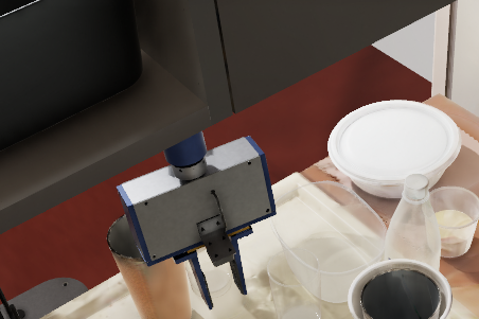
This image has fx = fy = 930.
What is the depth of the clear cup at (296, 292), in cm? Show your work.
True size ~ 6.2 cm
Opposite edges: (272, 295), (320, 291)
Size in the image = sqrt((320 - 272)**2 + (295 - 291)**2) = 48 px
Distance from the camera = focal length * true size / size in the image = 930 * 6.2 / 48 = 120.1 cm
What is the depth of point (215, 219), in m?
0.994
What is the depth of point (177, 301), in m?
1.221
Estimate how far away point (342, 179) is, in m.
1.428
